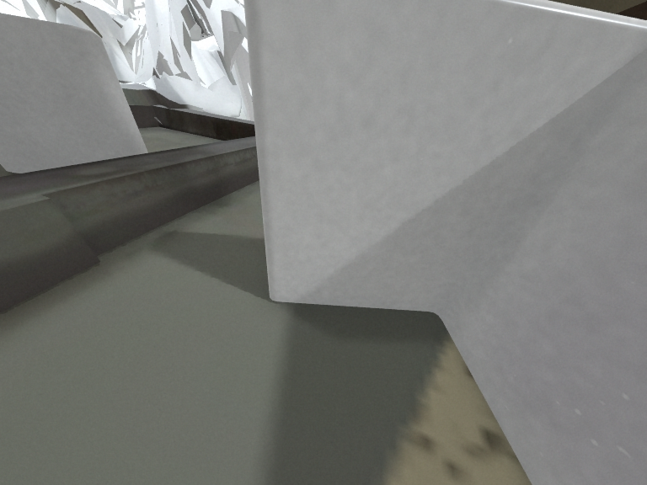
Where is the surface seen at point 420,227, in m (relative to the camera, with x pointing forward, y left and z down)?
(0.056, -0.029, -0.004)

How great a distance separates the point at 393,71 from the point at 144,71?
0.521 meters

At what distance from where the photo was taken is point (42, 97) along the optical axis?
0.388ft

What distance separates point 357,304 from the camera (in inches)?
3.08

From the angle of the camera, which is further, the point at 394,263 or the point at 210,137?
the point at 210,137

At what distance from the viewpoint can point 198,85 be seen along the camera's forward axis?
0.327 m

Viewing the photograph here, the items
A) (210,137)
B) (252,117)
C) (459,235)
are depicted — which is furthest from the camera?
(252,117)

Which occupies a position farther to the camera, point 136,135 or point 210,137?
point 210,137

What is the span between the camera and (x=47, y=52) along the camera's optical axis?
10.8 cm

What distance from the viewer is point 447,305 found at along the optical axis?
0.076m

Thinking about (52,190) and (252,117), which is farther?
(252,117)

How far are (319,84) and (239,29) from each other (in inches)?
15.63

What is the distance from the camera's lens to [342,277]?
0.068m

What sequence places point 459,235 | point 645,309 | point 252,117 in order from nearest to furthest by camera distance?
point 645,309
point 459,235
point 252,117

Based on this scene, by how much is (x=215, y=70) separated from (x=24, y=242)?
53.0 cm

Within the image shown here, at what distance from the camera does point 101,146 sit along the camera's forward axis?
0.137 m

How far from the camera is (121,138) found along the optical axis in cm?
13.6

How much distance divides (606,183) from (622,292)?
0.070 ft

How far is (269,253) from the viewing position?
2.45 inches

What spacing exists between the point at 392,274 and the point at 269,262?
4.4 cm

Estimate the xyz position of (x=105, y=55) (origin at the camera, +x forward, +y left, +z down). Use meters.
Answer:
(0.120, 0.139, -0.120)

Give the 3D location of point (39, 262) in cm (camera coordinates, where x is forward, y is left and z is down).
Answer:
(6.7, 10.1, 0.7)

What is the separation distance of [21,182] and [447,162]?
0.148 m
